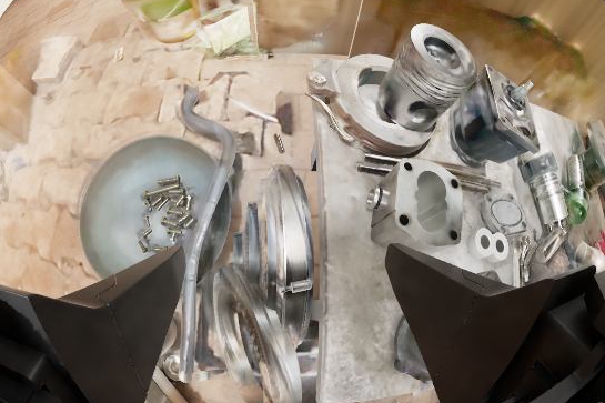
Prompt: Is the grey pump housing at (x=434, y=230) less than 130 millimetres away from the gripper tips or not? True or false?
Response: False.

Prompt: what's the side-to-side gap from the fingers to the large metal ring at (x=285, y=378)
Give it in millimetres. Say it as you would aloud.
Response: Right: sixteen millimetres.

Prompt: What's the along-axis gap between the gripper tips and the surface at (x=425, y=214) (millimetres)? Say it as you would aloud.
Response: Two hundred two millimetres.

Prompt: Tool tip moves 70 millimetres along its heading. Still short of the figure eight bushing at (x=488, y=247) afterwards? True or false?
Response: True.

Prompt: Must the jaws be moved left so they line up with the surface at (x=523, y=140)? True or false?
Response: False.

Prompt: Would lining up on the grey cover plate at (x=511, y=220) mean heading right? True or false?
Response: True.

